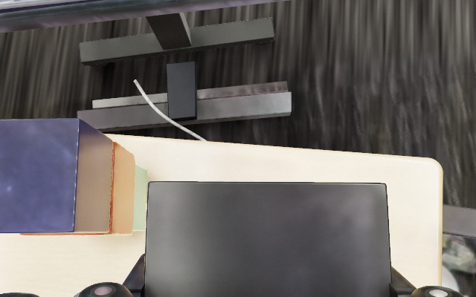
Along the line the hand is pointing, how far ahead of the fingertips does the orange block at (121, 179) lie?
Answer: about 11.1cm
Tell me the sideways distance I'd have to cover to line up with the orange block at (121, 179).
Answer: 7.3cm to the left
